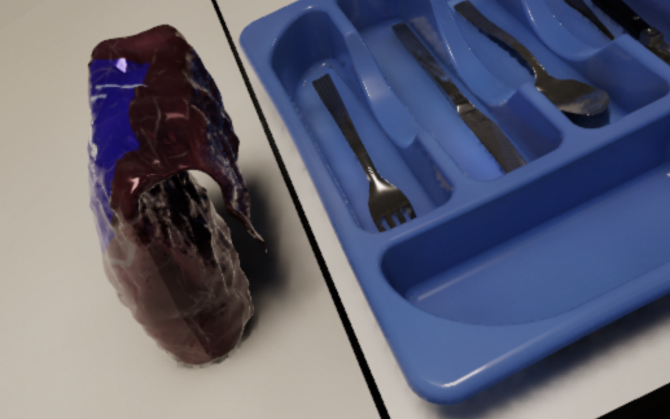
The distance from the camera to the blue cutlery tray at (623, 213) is 12.9in.
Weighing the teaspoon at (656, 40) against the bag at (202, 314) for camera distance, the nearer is the bag.
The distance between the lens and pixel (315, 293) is 14.0in.
